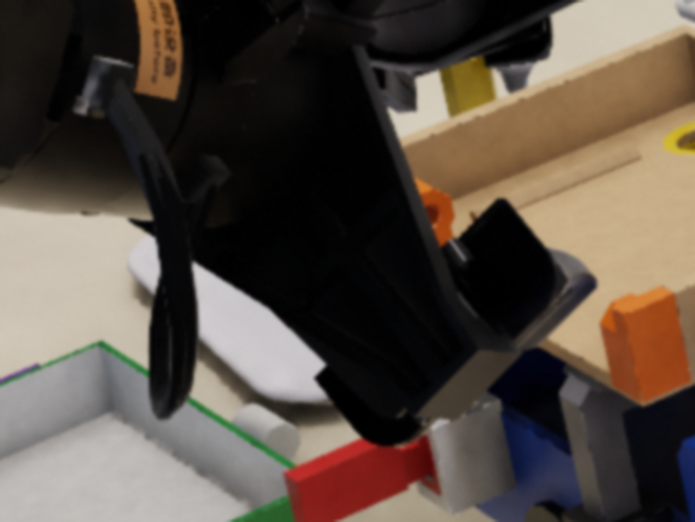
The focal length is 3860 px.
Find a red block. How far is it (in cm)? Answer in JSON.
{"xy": [317, 507], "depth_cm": 114.7}
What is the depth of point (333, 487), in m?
1.148
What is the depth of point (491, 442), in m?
1.163
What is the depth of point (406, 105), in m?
1.457
